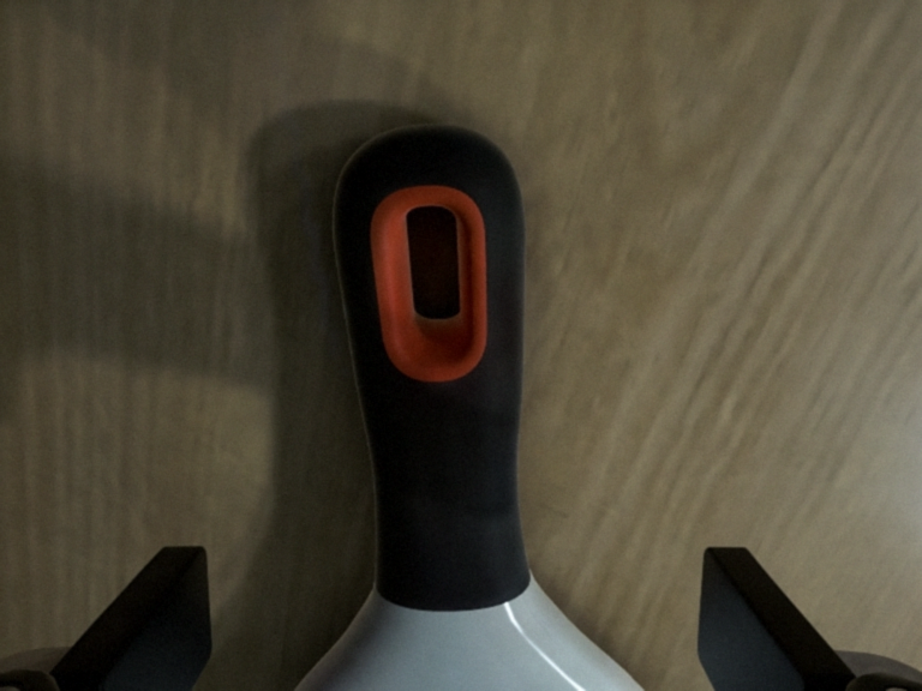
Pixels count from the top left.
From the wrist camera view, how far is the surface at [693, 667] from the fingertips? No need to be exact.
=> 12 centimeters.
Give the straight-line distance between the surface at [23, 502] and the tool tip. No need to be exact.
=> 12 centimeters.
How far left/right must the TCP travel to sit in line with the surface at [818, 493]? No need to be exact.
=> Right 9 centimeters.
What is the projected distance from the fingertips to the surface at [818, 493] along the approach direction? No need to be exact.
=> 5 centimeters.
